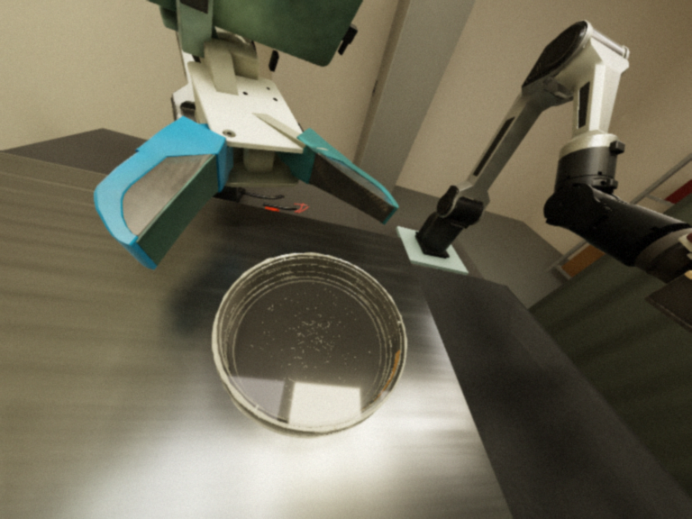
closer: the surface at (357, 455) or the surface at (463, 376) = The surface at (357, 455).
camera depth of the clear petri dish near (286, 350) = 10 cm.
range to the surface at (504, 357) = 35 cm.
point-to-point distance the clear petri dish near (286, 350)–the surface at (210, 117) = 15 cm.
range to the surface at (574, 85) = 32 cm.
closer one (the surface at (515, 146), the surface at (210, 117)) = The surface at (210, 117).
